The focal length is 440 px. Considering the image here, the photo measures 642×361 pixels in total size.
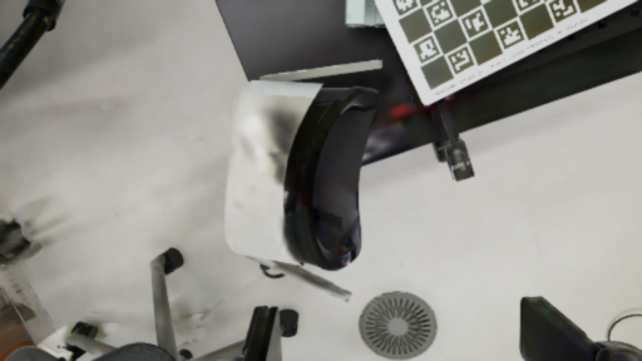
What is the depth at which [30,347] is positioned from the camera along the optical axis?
3.443 ft

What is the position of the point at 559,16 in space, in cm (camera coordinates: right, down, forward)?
(17.8, -12.2, 32.8)

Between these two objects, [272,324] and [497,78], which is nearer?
[272,324]

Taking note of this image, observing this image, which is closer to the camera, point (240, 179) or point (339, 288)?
point (240, 179)

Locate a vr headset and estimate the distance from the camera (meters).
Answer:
[312,125], 0.343 meters

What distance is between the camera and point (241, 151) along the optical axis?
349mm

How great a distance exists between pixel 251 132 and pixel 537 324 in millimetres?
254

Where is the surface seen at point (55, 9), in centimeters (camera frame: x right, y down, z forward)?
(-20.3, -13.1, 33.6)

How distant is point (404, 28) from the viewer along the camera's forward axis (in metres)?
0.342

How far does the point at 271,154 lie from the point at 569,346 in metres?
0.256

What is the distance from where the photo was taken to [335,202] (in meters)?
0.433

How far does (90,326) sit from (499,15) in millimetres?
1489

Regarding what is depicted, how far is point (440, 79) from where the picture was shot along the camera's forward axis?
34.9cm

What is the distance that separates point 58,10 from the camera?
1.111 ft

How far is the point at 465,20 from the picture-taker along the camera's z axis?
13.23 inches

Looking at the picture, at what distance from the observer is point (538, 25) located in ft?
1.087

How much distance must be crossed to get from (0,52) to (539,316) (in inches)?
14.33

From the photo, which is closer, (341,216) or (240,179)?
(240,179)
